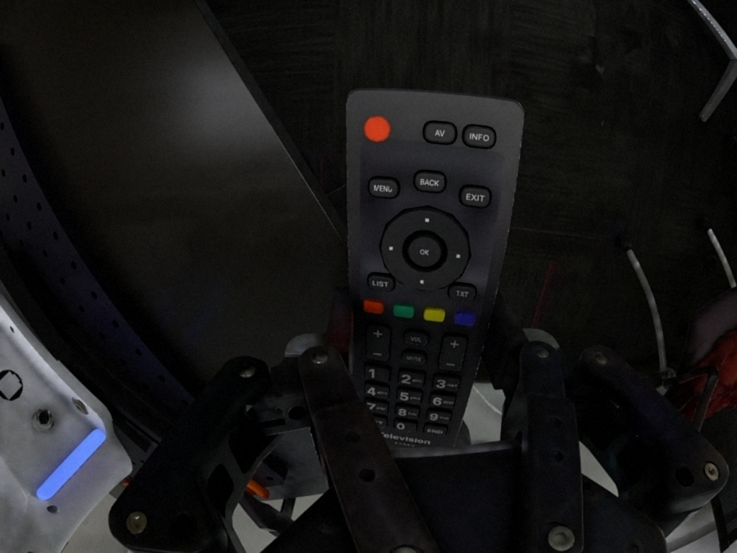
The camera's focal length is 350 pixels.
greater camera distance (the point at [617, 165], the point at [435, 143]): The point at [617, 165]
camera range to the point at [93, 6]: 11 cm
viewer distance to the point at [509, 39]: 76 cm
